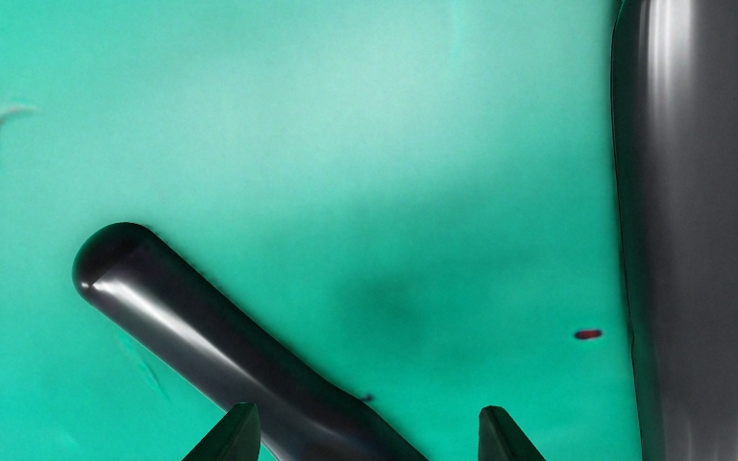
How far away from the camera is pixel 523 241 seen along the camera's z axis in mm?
125

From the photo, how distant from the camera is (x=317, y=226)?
4.94 inches

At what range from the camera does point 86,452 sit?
0.574 feet

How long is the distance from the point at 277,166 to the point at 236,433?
7.2cm

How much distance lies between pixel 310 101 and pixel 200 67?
3.2 centimetres

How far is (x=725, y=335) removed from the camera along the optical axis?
116mm

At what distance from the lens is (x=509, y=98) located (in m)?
0.108

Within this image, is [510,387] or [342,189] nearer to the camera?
[342,189]

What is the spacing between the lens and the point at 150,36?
4.11 inches

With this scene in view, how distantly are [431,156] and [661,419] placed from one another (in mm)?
128

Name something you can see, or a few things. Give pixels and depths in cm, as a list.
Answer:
- black handle (118, 282): 11.8 cm

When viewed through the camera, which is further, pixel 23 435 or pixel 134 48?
pixel 23 435

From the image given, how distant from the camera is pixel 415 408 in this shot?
0.157 m

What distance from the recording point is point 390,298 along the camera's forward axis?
136 mm

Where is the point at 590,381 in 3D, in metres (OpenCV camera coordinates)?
(0.085, 0.058, 0.148)

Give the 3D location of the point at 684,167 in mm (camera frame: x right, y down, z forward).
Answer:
(81, -16, 99)

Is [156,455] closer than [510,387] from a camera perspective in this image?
No

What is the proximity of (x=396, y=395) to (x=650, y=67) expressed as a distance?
13.4cm
